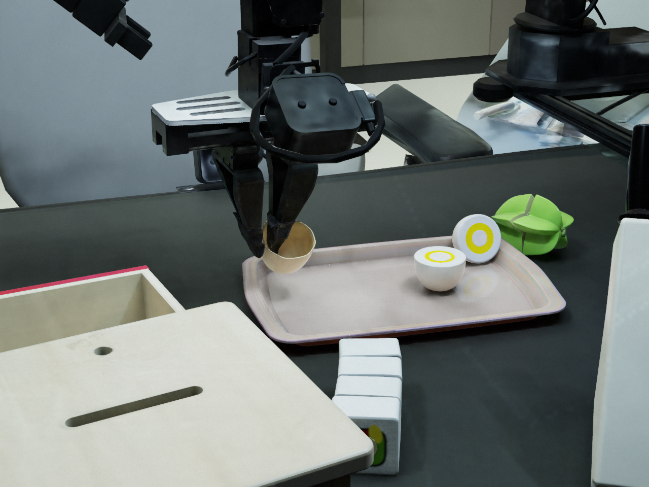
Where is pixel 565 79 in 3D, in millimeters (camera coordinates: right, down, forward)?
(293, -200, 1264)

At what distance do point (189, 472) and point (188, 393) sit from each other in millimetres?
63

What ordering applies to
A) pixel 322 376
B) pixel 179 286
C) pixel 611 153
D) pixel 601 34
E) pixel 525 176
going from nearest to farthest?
1. pixel 322 376
2. pixel 179 286
3. pixel 525 176
4. pixel 611 153
5. pixel 601 34

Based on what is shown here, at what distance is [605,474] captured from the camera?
1.723ft

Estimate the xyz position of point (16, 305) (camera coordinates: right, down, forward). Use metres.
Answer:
(-0.170, 0.034, 0.575)

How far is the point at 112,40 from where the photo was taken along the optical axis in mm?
1160

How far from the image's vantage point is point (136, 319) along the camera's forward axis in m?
0.608

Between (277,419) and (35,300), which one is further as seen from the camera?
(35,300)

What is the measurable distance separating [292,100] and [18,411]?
10.38 inches

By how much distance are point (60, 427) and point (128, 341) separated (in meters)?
0.074

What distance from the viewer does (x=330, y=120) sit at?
0.613 metres

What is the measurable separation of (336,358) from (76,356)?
0.832 feet

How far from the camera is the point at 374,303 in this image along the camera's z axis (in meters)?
0.765

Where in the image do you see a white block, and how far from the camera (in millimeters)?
(348, 386), 588 millimeters

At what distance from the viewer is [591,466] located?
56.1 cm

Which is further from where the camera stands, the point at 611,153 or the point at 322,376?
the point at 611,153

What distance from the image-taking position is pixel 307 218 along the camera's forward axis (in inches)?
36.63

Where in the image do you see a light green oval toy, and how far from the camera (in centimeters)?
(548, 220), 82.5 centimeters

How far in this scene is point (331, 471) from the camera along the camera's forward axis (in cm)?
39.7
